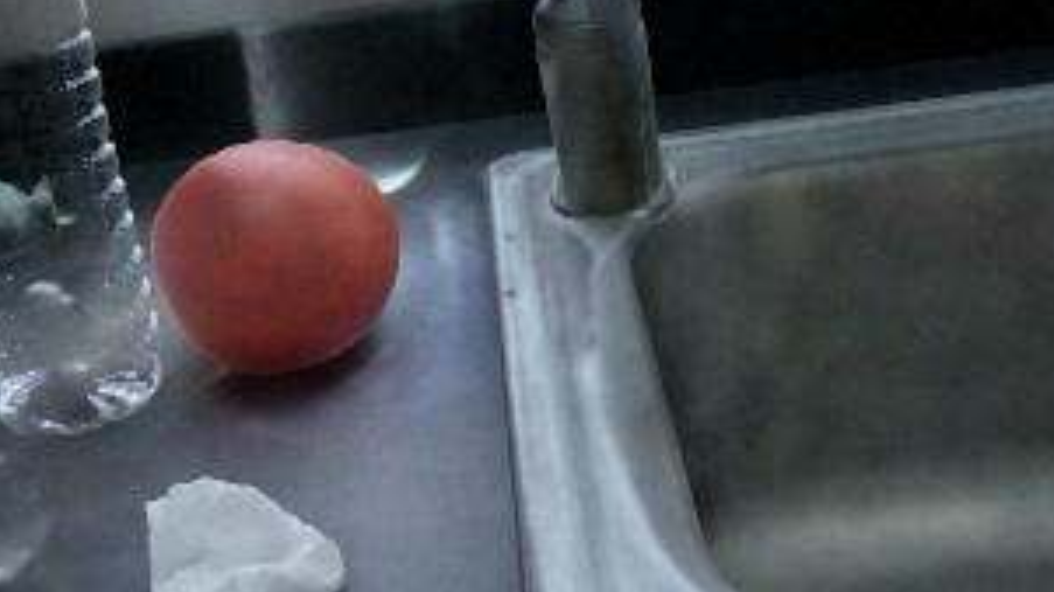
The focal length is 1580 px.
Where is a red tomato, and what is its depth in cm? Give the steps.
Location: (264, 222)
Edge pixels: (150, 257), (399, 257)
Apparent size = 399 − 150 = 249 px
Real size ≈ 7.8 cm
Distance = focal length × real size ÷ apparent size = 1580 × 7.8 ÷ 249 = 49.5 cm
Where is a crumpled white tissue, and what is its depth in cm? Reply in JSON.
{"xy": [211, 544], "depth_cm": 40.4}
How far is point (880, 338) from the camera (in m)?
0.626
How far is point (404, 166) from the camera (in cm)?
66.6
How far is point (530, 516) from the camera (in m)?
0.412
